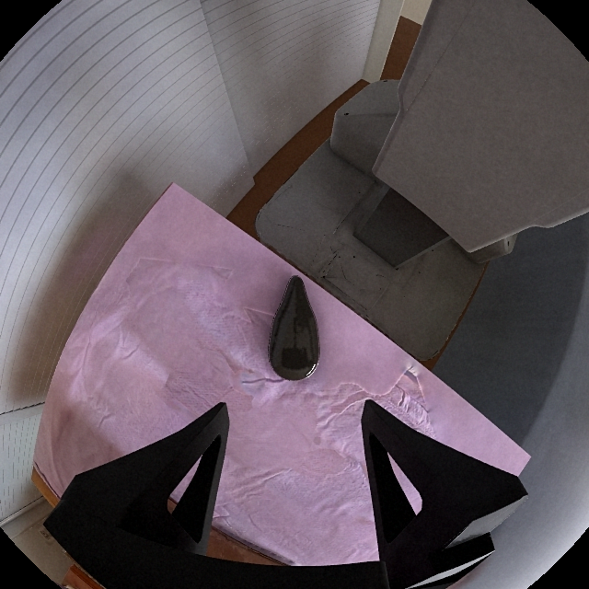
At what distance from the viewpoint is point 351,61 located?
667 mm

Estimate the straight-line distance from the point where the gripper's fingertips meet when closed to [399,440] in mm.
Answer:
53

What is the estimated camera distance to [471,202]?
0.20 m

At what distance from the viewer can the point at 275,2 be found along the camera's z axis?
0.27m

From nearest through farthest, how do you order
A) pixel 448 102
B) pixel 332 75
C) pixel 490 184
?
pixel 448 102 < pixel 490 184 < pixel 332 75

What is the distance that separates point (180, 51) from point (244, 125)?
12.77 inches

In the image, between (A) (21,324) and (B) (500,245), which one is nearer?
(A) (21,324)

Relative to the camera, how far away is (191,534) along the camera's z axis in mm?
60

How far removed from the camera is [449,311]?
50.4 cm

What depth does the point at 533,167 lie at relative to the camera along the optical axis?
0.386 ft

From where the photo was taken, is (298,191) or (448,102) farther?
(298,191)

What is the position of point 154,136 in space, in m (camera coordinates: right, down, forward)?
(-0.239, -0.268, 0.337)

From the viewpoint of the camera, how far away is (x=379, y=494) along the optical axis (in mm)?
73

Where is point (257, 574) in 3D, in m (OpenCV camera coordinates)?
(-0.006, 0.047, 0.024)

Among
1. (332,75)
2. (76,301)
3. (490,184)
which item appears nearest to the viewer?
(490,184)

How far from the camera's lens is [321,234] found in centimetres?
52.3

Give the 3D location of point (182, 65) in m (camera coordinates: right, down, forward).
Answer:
(-0.176, -0.360, 0.266)

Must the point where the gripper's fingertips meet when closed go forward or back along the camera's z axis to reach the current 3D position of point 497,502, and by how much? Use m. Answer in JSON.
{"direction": "back", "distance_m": 0.079}

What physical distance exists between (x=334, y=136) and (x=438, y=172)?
14.79 inches

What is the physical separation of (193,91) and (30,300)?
46.0 centimetres

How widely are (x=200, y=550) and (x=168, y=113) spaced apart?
512 millimetres

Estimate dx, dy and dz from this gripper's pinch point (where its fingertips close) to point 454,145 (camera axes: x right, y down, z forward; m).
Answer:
(0.134, -0.179, 0.057)

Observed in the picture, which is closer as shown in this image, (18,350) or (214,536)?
(214,536)

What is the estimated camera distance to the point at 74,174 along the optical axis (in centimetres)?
24.8

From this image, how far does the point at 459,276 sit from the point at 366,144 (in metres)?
0.36

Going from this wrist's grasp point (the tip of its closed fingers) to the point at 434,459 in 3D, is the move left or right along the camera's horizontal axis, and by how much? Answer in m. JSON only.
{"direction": "right", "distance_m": 0.036}

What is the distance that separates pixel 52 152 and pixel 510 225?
53.5 centimetres
